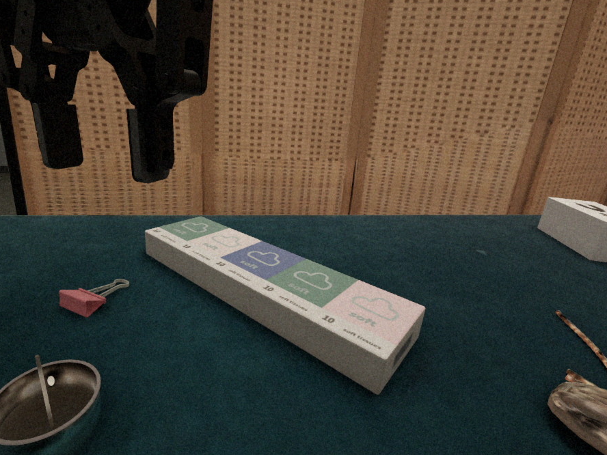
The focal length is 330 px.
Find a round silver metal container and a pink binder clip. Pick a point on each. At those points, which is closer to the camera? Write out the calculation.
Round silver metal container: at (55, 403), depth ≈ 18.0 cm
Pink binder clip: at (73, 301), depth ≈ 26.5 cm
Compare the depths: 18.0 < 26.5
Answer: round silver metal container
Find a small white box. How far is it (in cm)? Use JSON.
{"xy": [586, 221], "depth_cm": 44.6}
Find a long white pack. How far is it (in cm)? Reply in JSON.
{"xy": [380, 329], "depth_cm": 22.2}
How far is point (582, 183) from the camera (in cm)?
105.4
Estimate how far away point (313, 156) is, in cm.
100.5
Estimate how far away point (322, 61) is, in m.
0.92
